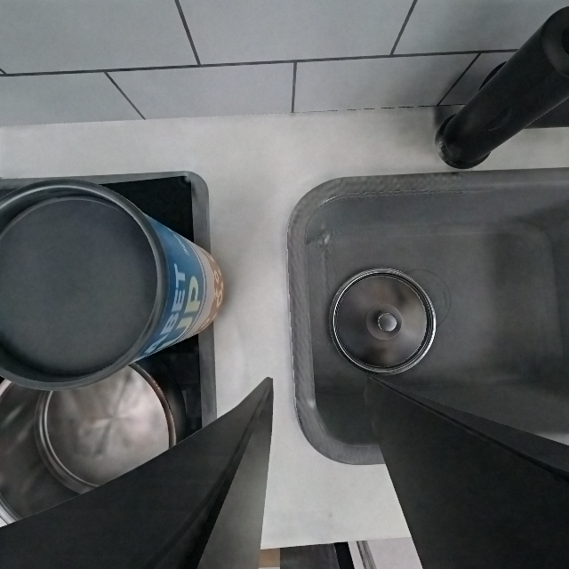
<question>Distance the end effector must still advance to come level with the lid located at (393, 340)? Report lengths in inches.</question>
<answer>3.8 inches</answer>
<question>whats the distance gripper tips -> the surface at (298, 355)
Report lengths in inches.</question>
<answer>2.1 inches</answer>
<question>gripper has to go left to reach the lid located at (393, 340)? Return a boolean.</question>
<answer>false</answer>
